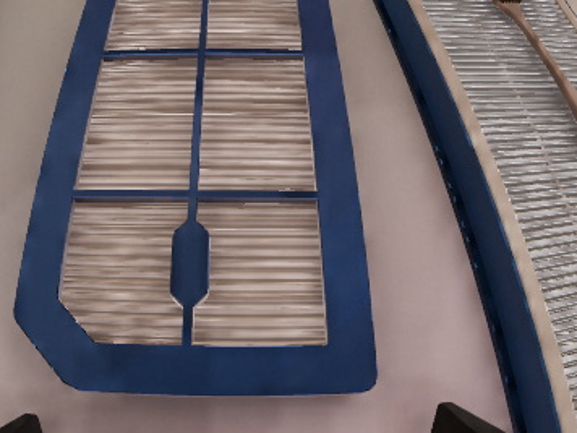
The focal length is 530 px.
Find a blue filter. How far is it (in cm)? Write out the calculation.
Pixel: (177, 85)
Endpoints: (45, 148), (352, 148)
Apparent span = 352 - 45 = 307 px
True span ≈ 8.6 cm
Distance from the camera = focal length * true span / apparent span = 530 * 8.6 / 307 = 14.8 cm
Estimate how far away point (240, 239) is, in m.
0.134
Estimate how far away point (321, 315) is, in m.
0.124
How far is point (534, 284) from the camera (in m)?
0.123
